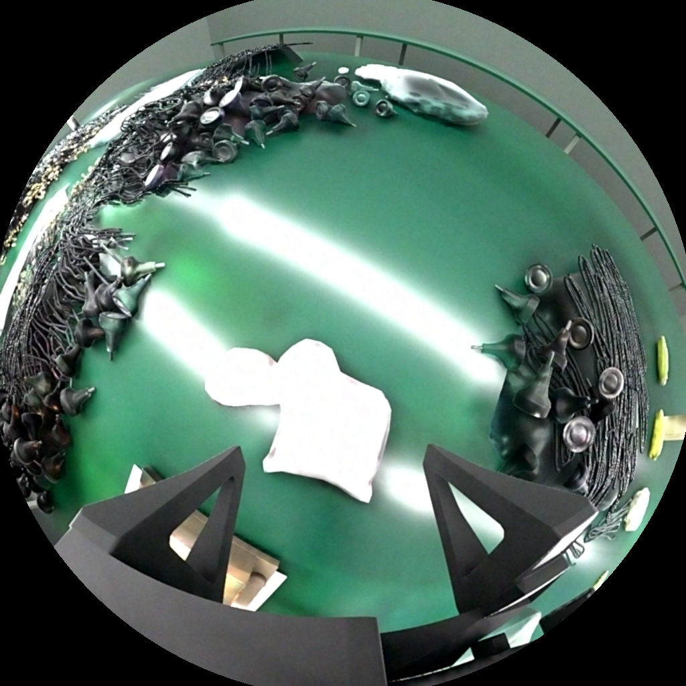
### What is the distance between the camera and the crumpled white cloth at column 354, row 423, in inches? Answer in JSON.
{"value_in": 4.5}

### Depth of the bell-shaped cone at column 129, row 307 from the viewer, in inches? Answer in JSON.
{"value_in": 5.3}

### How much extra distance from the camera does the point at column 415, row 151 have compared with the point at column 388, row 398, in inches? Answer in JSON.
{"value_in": 2.5}

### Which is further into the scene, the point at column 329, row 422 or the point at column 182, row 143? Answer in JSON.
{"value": "point at column 182, row 143"}

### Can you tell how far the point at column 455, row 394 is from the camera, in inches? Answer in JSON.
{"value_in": 5.9}

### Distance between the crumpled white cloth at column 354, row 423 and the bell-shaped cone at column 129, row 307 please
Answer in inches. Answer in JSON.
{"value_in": 7.1}

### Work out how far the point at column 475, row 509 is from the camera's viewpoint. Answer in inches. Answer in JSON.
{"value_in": 5.2}

